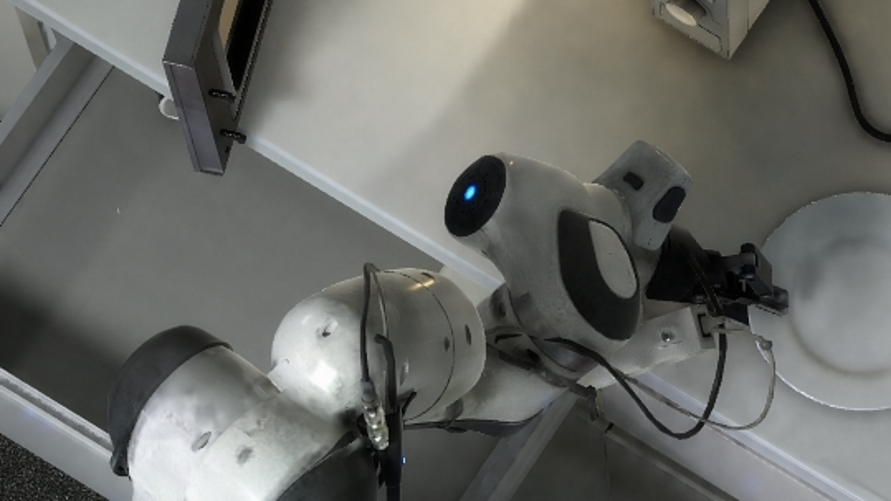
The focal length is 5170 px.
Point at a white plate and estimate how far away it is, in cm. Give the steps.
Pixel: (875, 250)
Edge pixels: (840, 408), (889, 195)
Apparent span = sqrt((889 - 840)**2 + (408 - 195)**2) = 219 px
Physical span ~ 18.9 cm
Depth = focal length * physical span / apparent span = 5170 * 18.9 / 219 = 446.2 cm
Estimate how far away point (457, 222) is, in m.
3.983
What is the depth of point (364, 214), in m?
4.317
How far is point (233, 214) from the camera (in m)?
4.504
